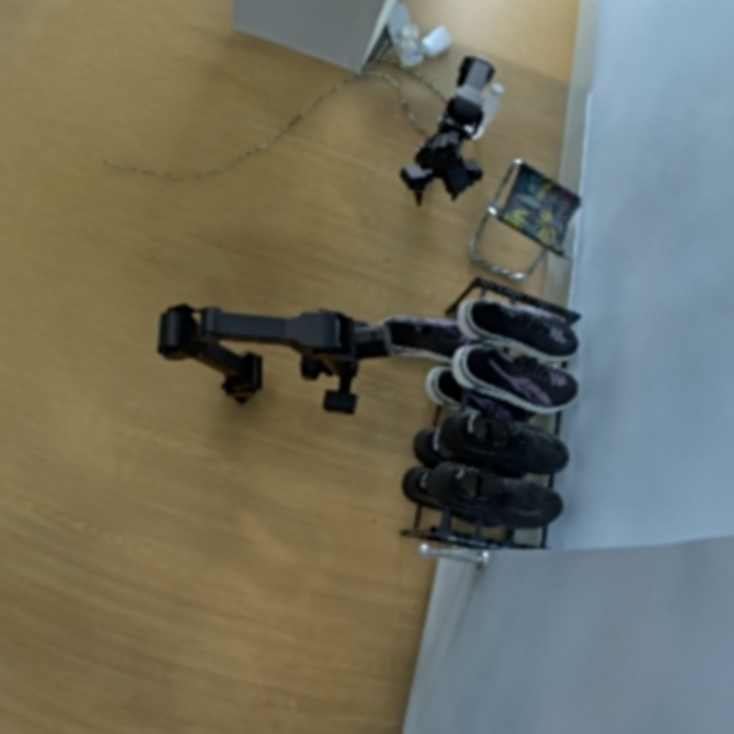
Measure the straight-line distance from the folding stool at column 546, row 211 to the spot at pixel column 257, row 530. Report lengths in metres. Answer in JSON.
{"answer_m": 1.03}
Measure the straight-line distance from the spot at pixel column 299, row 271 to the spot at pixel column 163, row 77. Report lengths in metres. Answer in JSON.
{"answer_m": 0.74}
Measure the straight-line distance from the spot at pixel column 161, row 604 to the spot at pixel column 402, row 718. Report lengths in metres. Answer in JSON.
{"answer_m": 0.57}
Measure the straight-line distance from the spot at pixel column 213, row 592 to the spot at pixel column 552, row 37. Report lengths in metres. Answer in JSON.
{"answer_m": 2.17}
